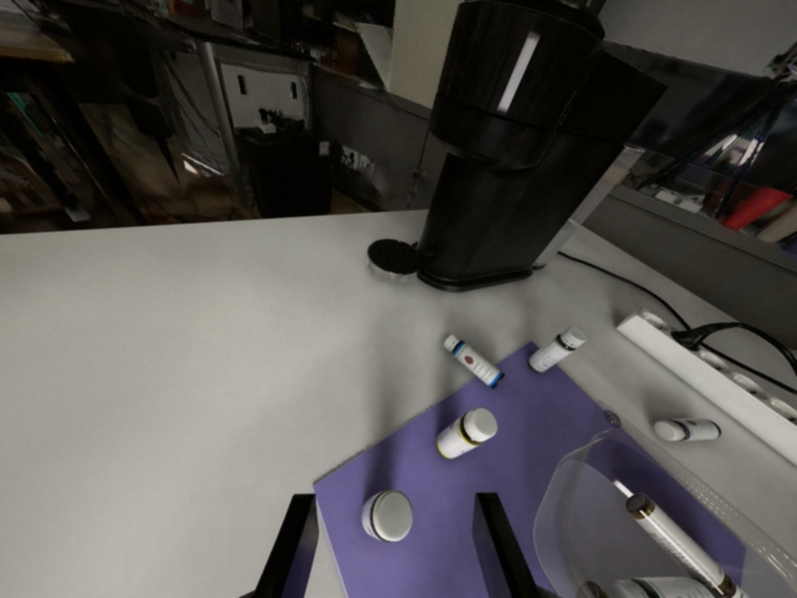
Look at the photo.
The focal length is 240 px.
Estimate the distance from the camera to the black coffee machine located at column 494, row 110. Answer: 21.6 cm.
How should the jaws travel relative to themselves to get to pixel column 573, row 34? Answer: 13.4 cm to the right; 25.6 cm up; 14.3 cm forward.
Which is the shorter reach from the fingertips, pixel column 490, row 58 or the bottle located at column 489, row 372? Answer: The bottle located at column 489, row 372.
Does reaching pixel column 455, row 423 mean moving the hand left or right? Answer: Right.
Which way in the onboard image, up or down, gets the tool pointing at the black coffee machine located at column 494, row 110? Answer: Up.
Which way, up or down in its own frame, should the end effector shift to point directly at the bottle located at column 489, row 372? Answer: Down.
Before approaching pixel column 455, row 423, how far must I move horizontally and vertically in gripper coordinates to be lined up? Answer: 4.9 cm to the right; 4.8 cm down.
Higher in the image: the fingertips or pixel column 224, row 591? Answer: The fingertips.
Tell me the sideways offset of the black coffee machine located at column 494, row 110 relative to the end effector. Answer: 8.8 cm to the right.
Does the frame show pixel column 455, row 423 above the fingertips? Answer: Yes.
